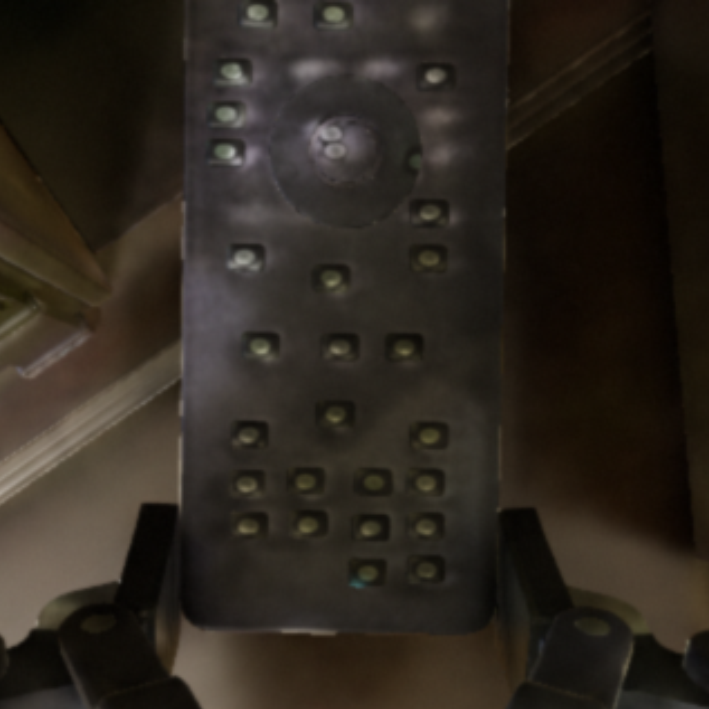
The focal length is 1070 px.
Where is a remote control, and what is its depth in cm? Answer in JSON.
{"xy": [343, 262], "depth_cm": 18.9}
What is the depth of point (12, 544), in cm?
25.0
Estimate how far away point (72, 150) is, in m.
0.24
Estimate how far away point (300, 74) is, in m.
0.19
